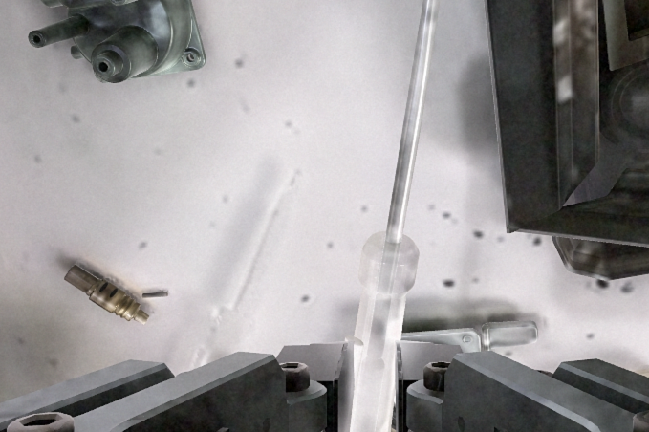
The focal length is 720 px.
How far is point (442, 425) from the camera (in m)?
0.095
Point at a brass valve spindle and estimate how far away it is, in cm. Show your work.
Pixel: (102, 292)
Endpoints: (68, 271), (147, 320)
Size in pixels = sqrt((147 - 68)**2 + (320 - 271)**2) = 93 px
Physical size ~ 3.5 cm
Depth = focal length * physical size / size in pixels = 720 * 3.5 / 93 = 27.1 cm
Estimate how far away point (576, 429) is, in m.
0.067
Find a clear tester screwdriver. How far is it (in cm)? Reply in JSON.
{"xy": [373, 375], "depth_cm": 16.3}
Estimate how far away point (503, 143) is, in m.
0.211
